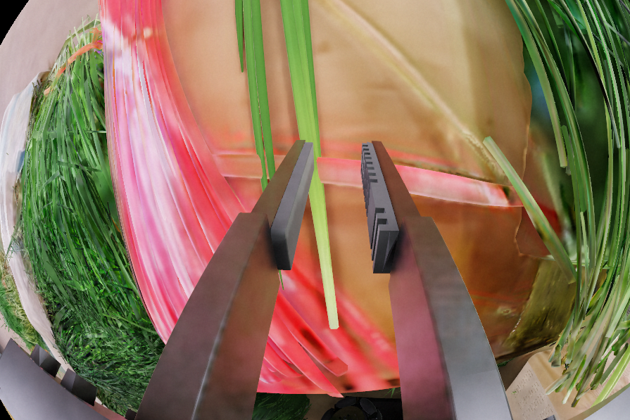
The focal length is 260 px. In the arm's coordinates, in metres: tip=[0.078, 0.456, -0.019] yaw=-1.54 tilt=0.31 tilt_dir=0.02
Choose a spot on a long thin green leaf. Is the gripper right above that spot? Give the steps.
Long thin green leaf: pixel (251, 21)
Going straight down, the gripper lands at: (338, 152)
Gap right in the image ≈ -0.043 m
Gap up in the image ≈ 0.069 m
Image right, in the arm's axes = (cos(yaw), sin(yaw)) = (cos(-1.54), sin(-1.54)) = (0.031, -1.000)
Image up, in the arm's axes = (-sin(yaw), cos(yaw)) = (1.000, 0.031)
Move = gap right × image right + gap up × image up = -0.043 × (0.031, -1.000) + 0.069 × (1.000, 0.031) = (0.068, 0.045) m
New position = tip + move = (0.078, 0.456) + (0.068, 0.045) = (0.146, 0.501) m
Distance to move = √(0.068² + 0.045²) = 0.082 m
Lined up (within 0.02 m)? 0.082 ≥ 0.02, so no
